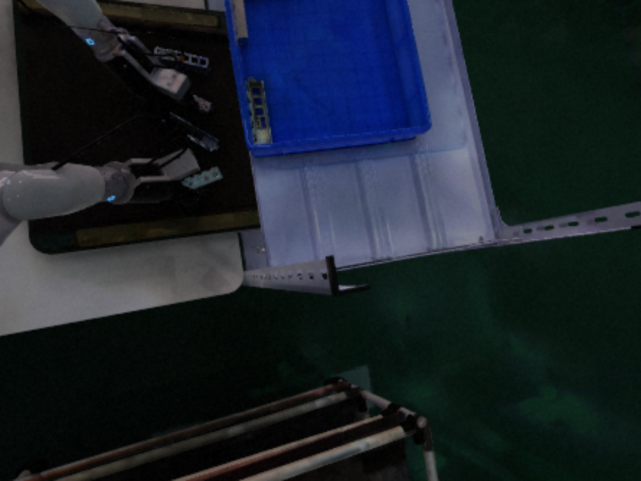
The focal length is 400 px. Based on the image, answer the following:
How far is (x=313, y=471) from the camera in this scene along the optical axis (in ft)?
3.441

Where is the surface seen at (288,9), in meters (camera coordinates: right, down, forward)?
(-0.064, -0.472, 0.803)

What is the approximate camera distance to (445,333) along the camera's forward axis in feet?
6.269

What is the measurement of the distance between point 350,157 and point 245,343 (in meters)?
1.090

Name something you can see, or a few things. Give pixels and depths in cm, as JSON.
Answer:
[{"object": "blue plastic bin", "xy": [321, 58], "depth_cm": 80.4}]

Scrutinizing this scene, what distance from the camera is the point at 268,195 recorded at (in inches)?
30.14

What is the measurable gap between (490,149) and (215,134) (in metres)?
1.643

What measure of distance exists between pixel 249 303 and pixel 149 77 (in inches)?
42.01

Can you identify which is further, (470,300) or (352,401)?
(470,300)

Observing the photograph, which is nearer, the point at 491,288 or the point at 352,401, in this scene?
the point at 352,401

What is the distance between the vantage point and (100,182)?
0.650 metres

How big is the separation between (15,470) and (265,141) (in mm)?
1457

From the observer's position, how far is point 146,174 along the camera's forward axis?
0.737m

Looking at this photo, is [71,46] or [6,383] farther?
[6,383]

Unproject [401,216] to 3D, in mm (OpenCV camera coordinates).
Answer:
(164, -49, 800)

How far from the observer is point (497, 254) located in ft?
6.732

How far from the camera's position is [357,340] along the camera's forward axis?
1779 mm

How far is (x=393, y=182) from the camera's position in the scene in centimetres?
80.5
